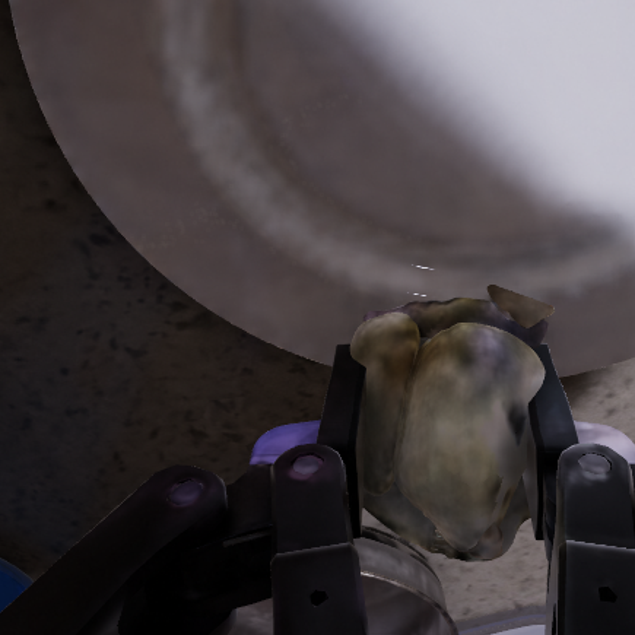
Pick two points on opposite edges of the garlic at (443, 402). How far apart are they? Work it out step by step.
True size ≈ 5.0 cm
Edge pixels: (427, 550), (455, 297)
Size in the image = √((455 − 427)² + (550 − 297)²) = 255 px
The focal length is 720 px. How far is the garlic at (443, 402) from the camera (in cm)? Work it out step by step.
Depth = focal length × true size ÷ size in the image = 720 × 5.0 ÷ 255 = 14.1 cm
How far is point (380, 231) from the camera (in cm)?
22.0
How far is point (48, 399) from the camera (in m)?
0.27
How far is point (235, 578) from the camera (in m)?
0.12
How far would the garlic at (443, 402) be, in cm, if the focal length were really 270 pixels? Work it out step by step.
Depth = focal length × true size ÷ size in the image = 270 × 5.0 ÷ 255 = 5.3 cm
